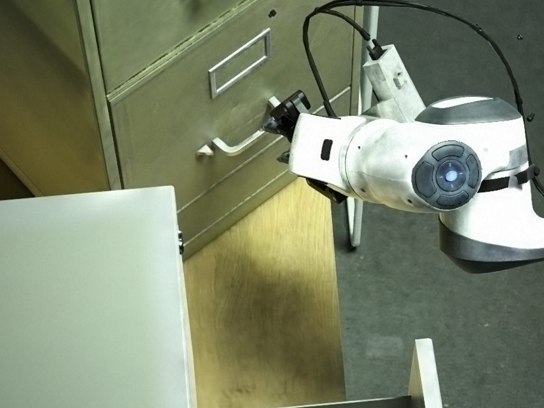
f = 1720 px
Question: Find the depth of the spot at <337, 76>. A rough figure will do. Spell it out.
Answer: two hundred twelve centimetres

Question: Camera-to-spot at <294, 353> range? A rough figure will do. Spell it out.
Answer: two hundred eleven centimetres

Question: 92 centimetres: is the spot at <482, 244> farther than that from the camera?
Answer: yes

